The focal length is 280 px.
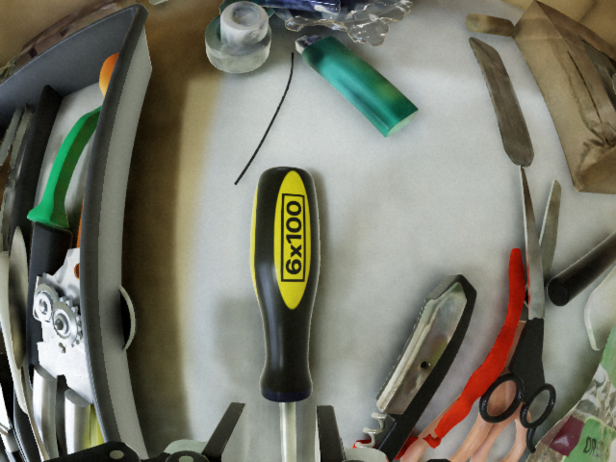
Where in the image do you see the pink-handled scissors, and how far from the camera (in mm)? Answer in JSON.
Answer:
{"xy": [468, 397], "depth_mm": 98}

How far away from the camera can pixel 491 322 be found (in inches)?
4.58

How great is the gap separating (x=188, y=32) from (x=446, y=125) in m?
0.188

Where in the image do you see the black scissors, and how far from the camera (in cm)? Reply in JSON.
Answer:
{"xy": [529, 373], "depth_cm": 9.7}

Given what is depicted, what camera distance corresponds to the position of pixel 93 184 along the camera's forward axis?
8.2 cm

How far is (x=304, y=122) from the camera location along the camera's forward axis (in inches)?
5.36

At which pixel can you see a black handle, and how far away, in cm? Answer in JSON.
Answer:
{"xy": [601, 258], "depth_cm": 10.2}

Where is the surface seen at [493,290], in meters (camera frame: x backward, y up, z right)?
(-0.119, -0.031, 0.096)

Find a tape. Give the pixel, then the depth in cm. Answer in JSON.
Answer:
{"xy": [247, 36], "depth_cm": 11.3}

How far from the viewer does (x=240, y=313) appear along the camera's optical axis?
0.394ft

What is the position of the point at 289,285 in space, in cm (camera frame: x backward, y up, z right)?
(-9.7, -1.9, -0.7)

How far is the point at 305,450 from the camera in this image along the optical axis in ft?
0.351

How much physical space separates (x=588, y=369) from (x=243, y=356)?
0.767ft

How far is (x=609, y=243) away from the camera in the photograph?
10.6 centimetres

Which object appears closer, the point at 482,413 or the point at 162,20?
the point at 482,413

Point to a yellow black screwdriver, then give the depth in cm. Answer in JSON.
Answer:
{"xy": [282, 296], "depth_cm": 9.7}

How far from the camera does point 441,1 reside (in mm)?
159

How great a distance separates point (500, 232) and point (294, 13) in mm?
171

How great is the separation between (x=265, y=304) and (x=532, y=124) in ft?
0.661

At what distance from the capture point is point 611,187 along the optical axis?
109 millimetres

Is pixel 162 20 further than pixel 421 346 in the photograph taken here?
Yes

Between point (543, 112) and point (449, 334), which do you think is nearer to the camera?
point (449, 334)
